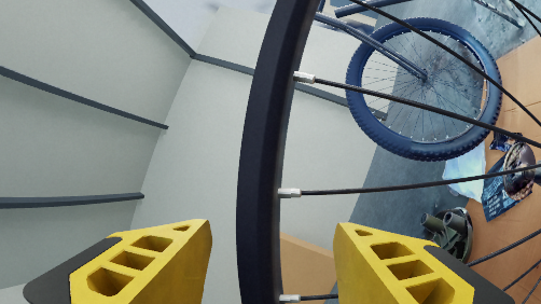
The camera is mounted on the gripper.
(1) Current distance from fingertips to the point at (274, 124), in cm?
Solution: 4.2 centimetres
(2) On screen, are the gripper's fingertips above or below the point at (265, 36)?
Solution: below
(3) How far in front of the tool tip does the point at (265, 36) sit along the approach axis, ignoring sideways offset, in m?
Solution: 0.029 metres
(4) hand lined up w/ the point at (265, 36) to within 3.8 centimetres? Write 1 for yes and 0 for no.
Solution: 0
